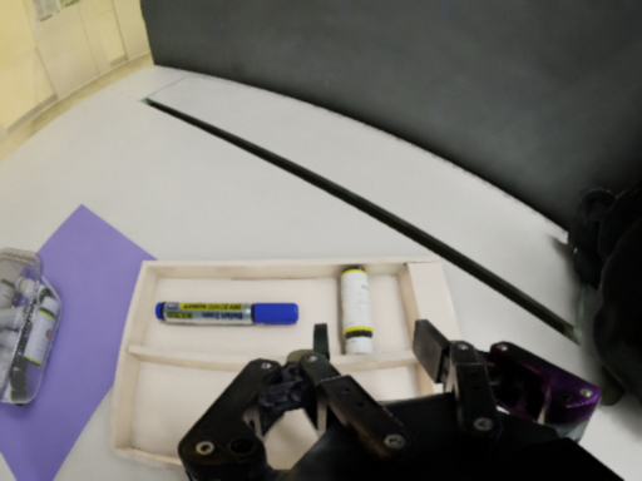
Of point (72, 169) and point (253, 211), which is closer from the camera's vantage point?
point (253, 211)

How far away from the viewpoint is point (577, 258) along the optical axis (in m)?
0.270

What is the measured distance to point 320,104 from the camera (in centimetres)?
48.9

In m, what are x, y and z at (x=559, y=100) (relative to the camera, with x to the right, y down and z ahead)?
(0.284, -0.166, 0.236)

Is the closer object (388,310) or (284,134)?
(388,310)

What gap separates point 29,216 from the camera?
0.325 meters

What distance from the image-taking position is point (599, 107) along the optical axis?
0.201m

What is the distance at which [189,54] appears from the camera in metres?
0.605

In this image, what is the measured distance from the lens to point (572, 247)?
0.908 ft

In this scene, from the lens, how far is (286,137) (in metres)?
0.425

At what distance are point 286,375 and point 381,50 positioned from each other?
416mm

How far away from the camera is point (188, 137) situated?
0.431m

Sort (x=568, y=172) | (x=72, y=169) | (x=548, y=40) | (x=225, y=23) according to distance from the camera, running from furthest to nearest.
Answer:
(x=225, y=23)
(x=72, y=169)
(x=568, y=172)
(x=548, y=40)

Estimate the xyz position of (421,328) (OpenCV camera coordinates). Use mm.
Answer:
(54, 48, 146)

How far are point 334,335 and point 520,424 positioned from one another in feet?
0.615

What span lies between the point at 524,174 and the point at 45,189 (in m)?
0.798

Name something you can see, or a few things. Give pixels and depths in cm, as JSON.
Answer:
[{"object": "small white cylinder", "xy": [354, 296], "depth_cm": 23.7}]

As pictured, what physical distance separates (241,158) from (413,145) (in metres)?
0.258
